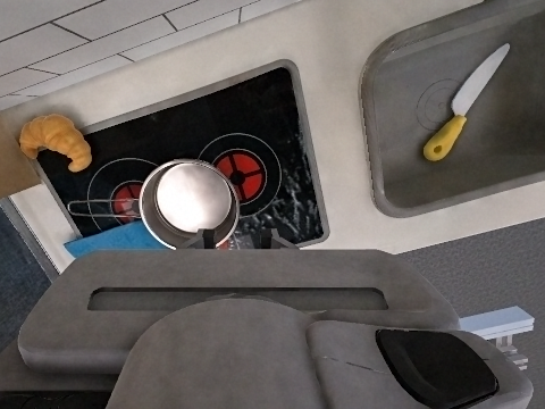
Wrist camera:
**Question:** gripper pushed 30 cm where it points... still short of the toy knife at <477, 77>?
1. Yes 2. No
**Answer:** 2

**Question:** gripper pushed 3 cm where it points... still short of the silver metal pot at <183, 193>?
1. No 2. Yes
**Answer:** 2

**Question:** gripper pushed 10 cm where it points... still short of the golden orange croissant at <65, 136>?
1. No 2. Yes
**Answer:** 1

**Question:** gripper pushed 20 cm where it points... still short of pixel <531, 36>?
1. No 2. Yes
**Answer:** 1

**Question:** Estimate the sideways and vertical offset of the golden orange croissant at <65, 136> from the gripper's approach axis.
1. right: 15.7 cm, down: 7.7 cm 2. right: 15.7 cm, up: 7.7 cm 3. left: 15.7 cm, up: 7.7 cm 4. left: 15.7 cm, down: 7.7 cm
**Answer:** 3

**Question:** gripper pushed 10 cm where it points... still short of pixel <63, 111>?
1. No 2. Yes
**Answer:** 1

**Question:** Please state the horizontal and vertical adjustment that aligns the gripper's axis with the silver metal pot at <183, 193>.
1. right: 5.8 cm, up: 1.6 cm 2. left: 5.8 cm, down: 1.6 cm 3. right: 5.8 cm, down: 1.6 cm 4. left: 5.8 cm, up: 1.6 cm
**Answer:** 4

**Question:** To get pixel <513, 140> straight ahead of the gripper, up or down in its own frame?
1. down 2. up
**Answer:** 2

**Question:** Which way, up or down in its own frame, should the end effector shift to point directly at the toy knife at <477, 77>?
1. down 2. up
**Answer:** 2

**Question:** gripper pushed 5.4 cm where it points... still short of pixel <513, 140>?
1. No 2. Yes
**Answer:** 2

